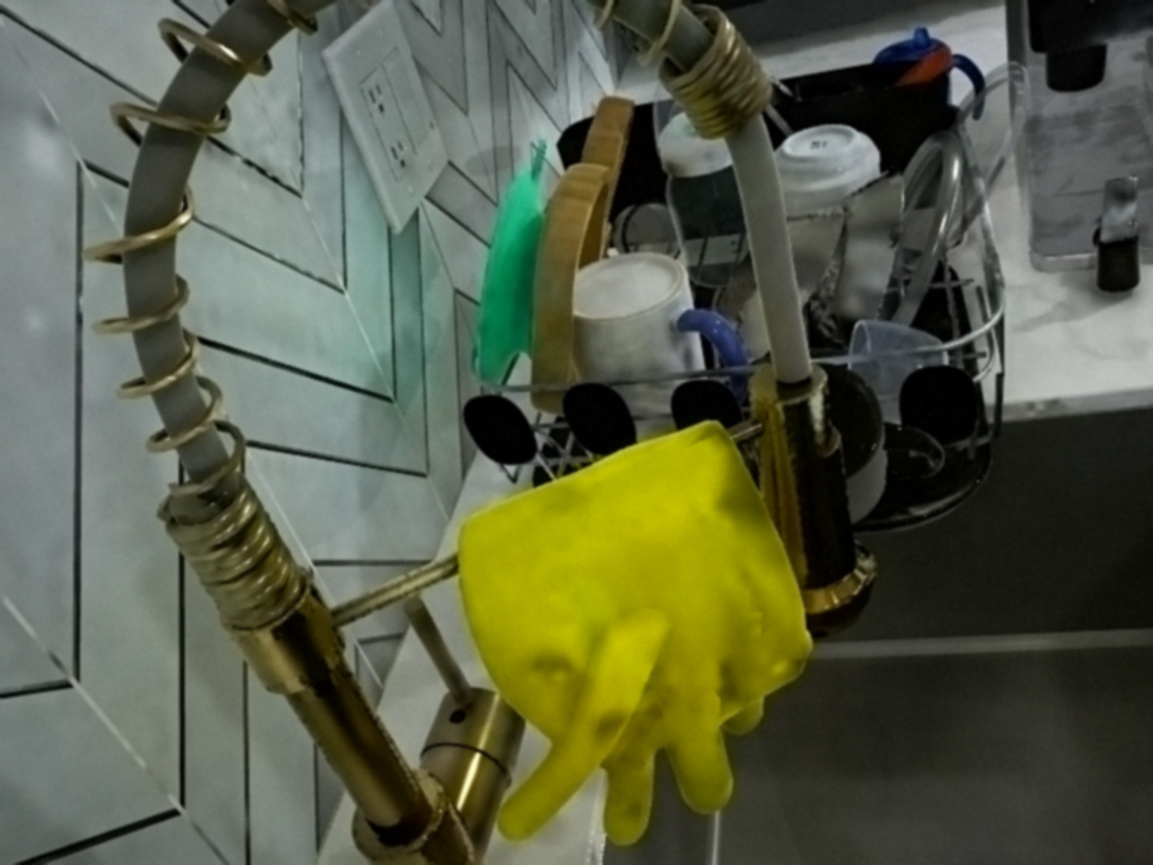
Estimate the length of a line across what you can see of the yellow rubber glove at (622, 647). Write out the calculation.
True size ≈ 11.8 cm
Edges: (498, 690), (798, 588)
Apparent size = √((798 − 498)² + (690 − 588)²) = 317 px
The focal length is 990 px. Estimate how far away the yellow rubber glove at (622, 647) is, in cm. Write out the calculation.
Depth = focal length × true size / apparent size = 990 × 11.8 / 317 = 36.9 cm
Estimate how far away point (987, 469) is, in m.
0.596
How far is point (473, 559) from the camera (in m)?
0.348
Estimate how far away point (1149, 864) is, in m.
0.636
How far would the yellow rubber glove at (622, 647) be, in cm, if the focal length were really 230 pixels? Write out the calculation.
Depth = focal length × true size / apparent size = 230 × 11.8 / 317 = 8.6 cm
